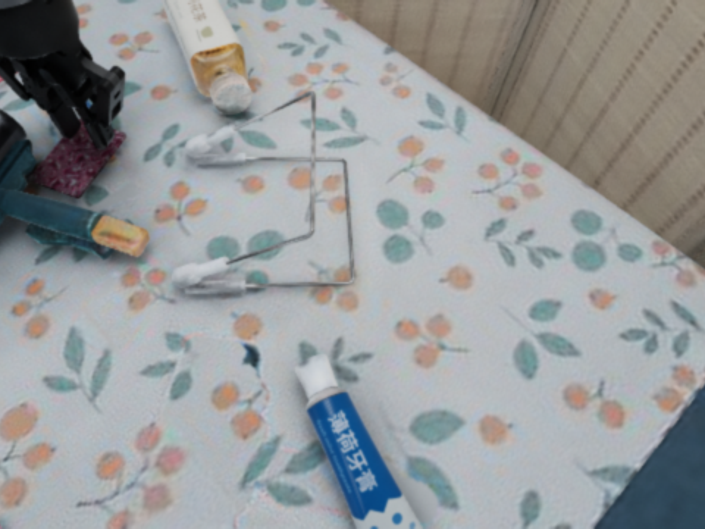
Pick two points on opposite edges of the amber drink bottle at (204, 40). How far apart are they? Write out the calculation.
Physical size ≈ 5.8 cm
Edges: (182, 50), (233, 28)
Apparent size = √((233 - 182)² + (50 - 28)²) = 56 px
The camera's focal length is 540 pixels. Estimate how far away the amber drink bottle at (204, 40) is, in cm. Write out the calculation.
Distance from the camera = focal length · physical size / apparent size = 540 · 5.8 / 56 = 55.9 cm
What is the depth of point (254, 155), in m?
0.550
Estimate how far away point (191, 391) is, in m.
0.432
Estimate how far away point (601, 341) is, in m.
0.461
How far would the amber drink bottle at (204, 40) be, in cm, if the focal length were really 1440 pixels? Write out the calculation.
Distance from the camera = focal length · physical size / apparent size = 1440 · 5.8 / 56 = 149.1 cm
